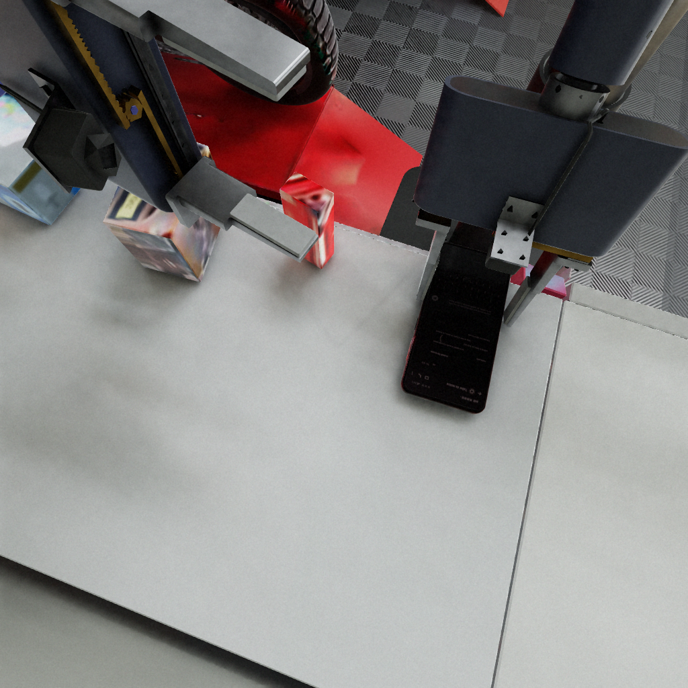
Need depth of the spot at (x=11, y=599) from the camera.
1: 97mm
2: 298mm
3: 55mm
4: 170mm
Answer:
2
Can you estimate how far the spot at (x=11, y=599) is from the spot at (x=50, y=6)?
1: 576mm
2: 387mm
Answer:
2
What is the distance between the camera and the spot at (x=84, y=546)?
1: 321mm
2: 1302mm
3: 512mm
4: 816mm
Answer:
1
Say the depth of the spot at (x=312, y=6).
1: 1116mm
2: 510mm
3: 233mm
Answer:
1
I need to know which of the spot at (x=589, y=51) and the spot at (x=232, y=82) is farther from the camera.
1: the spot at (x=589, y=51)
2: the spot at (x=232, y=82)
Answer:
2
What's the camera depth reading for the spot at (x=50, y=6)?
1: 66mm
2: 32mm
3: 16mm
4: 137mm
Answer:
4
The spot at (x=84, y=546) and the spot at (x=589, y=51): distance?
1: 493mm
2: 280mm
Answer:
1
How far is the spot at (x=287, y=26) away from the spot at (x=232, y=82)?
1: 780mm
2: 440mm
3: 1385mm
Answer:
2
